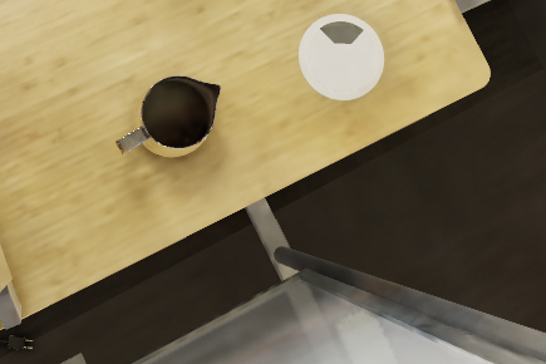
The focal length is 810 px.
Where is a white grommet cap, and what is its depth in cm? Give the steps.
Location: (324, 58)
Edge pixels: (307, 59), (376, 61)
Apparent span = √((376 - 307)² + (61 - 59)²) = 69 px
Physical span ≈ 7.3 cm
Distance from the camera = focal length × physical span / apparent span = 810 × 7.3 / 69 = 85.7 cm
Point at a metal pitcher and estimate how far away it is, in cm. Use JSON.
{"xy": [163, 131], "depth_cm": 81.4}
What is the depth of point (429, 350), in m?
0.781
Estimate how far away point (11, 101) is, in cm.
80.4
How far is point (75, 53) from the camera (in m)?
0.817
